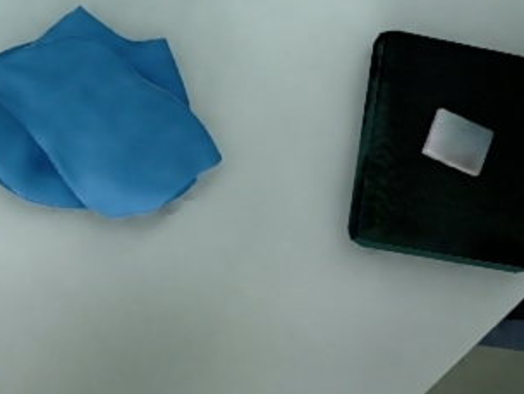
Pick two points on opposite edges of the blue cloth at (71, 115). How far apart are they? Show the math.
Actual size: about 9.0 cm
Edge pixels: (30, 41), (128, 216)
Size in pixels = sqrt((128 - 30)^2 + (216 - 41)^2) = 201 px
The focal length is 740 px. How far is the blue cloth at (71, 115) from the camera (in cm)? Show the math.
Depth = focal length * actual size / size in pixels = 740 * 9.0 / 201 = 33.1 cm
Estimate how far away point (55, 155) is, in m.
0.328
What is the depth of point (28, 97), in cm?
32.9
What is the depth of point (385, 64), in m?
0.357
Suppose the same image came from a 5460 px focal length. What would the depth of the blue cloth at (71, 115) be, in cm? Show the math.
Depth = focal length * actual size / size in pixels = 5460 * 9.0 / 201 = 244.5 cm
